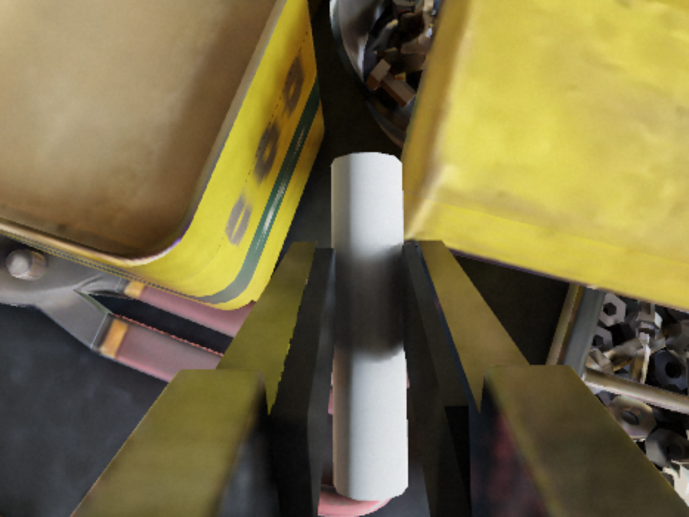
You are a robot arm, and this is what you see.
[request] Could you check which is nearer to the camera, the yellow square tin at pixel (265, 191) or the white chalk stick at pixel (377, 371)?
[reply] The white chalk stick is the nearer one.
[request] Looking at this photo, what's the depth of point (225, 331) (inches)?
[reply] 8.6 inches or so.
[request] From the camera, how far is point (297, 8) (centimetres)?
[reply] Around 16.0 centimetres.
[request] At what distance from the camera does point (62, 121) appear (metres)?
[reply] Looks like 0.165 metres.
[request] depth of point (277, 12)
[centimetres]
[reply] 14.4 centimetres or so.
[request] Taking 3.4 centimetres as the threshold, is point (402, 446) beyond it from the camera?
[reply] yes
